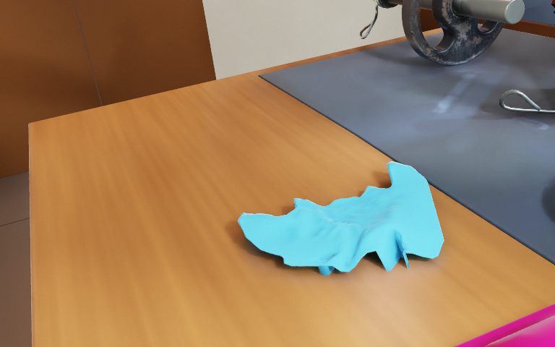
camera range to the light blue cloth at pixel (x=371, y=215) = 40.4 centimetres
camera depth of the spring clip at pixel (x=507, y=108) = 54.3 centimetres
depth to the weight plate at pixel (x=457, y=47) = 70.8 centimetres
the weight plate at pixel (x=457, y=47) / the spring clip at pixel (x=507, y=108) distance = 18.9 centimetres
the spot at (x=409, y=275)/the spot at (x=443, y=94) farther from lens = The spot at (x=443, y=94)
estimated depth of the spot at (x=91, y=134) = 66.5 centimetres
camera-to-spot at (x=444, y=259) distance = 36.2 centimetres
